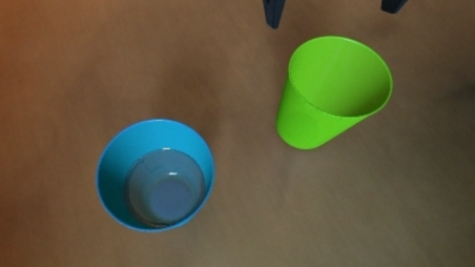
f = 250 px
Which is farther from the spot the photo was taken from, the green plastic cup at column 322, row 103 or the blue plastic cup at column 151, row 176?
green plastic cup
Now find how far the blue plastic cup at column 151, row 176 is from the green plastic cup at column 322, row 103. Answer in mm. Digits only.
191
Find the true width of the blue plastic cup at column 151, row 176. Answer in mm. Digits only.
79
